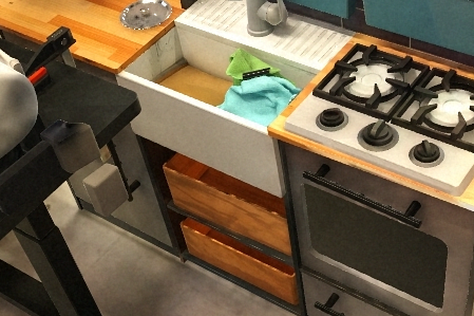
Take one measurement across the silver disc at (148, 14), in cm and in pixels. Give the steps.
Real size ≈ 9.6 cm
Edge pixels: (120, 14), (169, 14)
Size in pixels = 169 − 120 = 49 px
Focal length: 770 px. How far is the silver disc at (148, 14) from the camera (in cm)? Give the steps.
Depth = focal length × real size / size in pixels = 770 × 9.6 / 49 = 150.9 cm
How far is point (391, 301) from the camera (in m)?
1.38
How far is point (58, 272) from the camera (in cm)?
144.5
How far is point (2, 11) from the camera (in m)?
1.51
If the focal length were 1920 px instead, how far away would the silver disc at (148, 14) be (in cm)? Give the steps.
Depth = focal length × real size / size in pixels = 1920 × 9.6 / 49 = 376.2 cm
